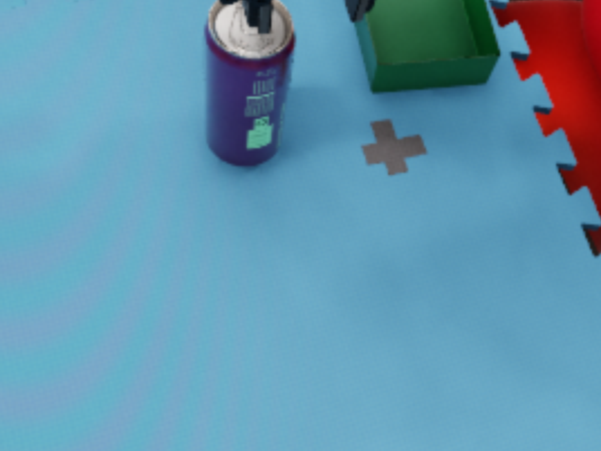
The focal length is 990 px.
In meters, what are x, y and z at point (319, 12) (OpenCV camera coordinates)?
(0.018, -0.179, 0.852)

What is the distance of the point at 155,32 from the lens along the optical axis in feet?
2.716

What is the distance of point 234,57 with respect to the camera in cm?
65.5

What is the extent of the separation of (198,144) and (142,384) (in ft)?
0.627

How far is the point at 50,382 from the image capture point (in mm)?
699

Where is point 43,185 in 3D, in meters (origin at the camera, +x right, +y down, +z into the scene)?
(-0.178, -0.029, 0.762)

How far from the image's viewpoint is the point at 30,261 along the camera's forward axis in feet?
2.413

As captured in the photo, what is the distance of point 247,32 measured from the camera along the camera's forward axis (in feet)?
2.166

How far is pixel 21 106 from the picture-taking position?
2.586 ft

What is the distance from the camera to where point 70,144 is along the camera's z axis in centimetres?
77.8

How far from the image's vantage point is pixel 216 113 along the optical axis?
72.2 cm

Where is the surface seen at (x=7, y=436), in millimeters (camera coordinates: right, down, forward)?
(-182, 135, 682)

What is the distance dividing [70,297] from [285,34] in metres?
0.235

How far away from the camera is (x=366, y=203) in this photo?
2.547ft
